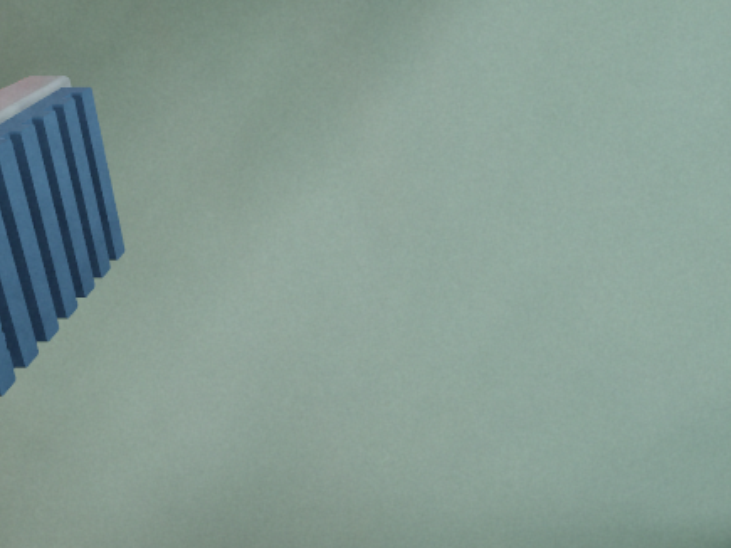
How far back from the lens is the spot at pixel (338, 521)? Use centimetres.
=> 25.6
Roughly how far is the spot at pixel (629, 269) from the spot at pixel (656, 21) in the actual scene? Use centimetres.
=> 5.9
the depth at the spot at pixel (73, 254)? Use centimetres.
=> 8.5
